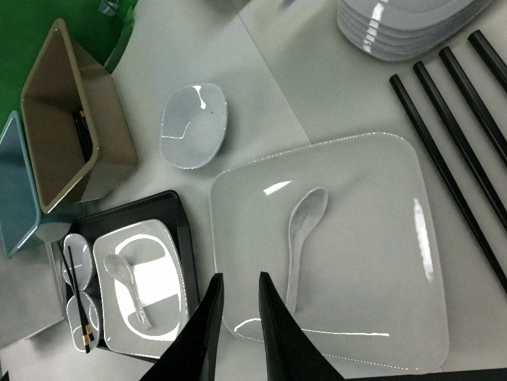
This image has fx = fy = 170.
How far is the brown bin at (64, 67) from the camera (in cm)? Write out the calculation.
Real size: about 22.1 cm
Opposite edges: (23, 124), (119, 96)
Apparent size = sqrt((119 - 23)^2 + (124 - 96)^2) = 100 px
Depth = focal length * real size / apparent size = 170 * 22.1 / 100 = 37.6 cm
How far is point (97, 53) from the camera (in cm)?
39.5
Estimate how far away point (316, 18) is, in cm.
21.7
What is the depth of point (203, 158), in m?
0.275
